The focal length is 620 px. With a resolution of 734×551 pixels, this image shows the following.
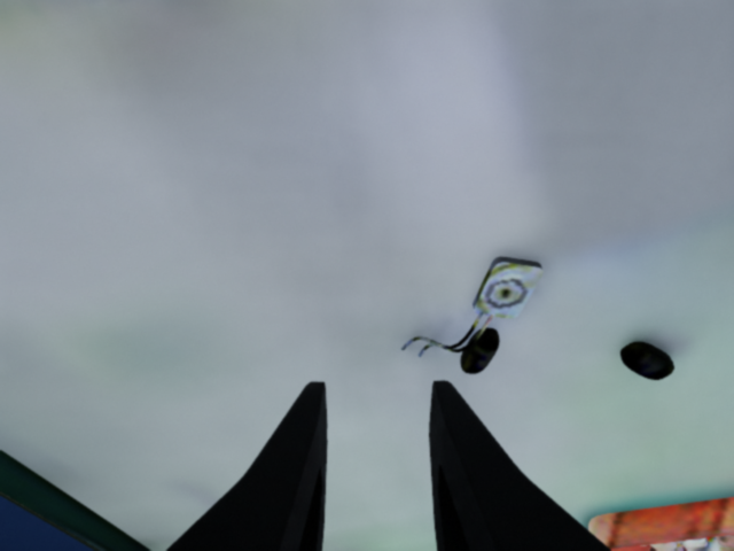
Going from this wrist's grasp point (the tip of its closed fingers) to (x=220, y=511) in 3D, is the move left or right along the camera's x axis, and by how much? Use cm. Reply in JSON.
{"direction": "left", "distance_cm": 1.9}

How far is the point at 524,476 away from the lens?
0.079 m

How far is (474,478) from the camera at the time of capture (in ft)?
0.258

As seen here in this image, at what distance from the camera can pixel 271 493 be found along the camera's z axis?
7.5 cm

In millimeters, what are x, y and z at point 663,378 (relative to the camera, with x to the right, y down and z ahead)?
(103, 36, 215)

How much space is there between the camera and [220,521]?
70 millimetres

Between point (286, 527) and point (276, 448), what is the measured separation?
18mm

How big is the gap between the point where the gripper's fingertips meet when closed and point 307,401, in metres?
0.019

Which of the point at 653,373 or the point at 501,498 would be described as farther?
the point at 653,373

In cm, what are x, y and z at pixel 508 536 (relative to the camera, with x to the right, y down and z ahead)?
(1.5, 2.8, 6.7)

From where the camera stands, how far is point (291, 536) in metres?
0.073

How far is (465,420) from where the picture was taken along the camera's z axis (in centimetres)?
9.5

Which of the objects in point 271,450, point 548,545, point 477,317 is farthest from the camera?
point 477,317

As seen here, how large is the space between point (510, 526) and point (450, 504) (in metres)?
0.035

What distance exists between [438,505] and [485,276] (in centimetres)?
9.4

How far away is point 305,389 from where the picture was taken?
0.108 meters

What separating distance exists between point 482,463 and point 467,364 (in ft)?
0.413

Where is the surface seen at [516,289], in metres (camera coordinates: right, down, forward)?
(0.045, 0.004, 0.187)

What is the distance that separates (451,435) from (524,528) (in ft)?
0.076

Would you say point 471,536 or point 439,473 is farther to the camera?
point 439,473

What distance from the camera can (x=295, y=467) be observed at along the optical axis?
0.081 m

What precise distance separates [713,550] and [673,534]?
0.059 meters

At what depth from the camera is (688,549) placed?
31.3cm

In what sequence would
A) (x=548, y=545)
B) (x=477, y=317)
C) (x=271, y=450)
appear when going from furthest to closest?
(x=477, y=317)
(x=271, y=450)
(x=548, y=545)

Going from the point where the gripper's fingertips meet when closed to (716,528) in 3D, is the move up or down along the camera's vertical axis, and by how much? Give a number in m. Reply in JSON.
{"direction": "down", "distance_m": 0.089}

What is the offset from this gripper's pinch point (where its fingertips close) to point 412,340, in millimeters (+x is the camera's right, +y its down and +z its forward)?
(13, -3, 89)
